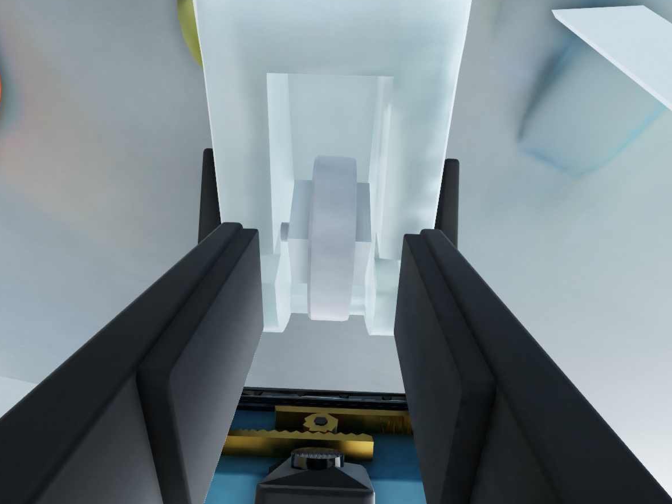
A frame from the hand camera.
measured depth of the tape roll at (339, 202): 7.7 centimetres.
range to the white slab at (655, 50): 13.7 centimetres.
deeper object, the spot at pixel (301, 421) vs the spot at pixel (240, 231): The spot at pixel (301, 421).
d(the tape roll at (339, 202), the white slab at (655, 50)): 14.0 centimetres.
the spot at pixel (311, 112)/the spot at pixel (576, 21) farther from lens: The spot at pixel (576, 21).
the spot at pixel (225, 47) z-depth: 6.9 centimetres.
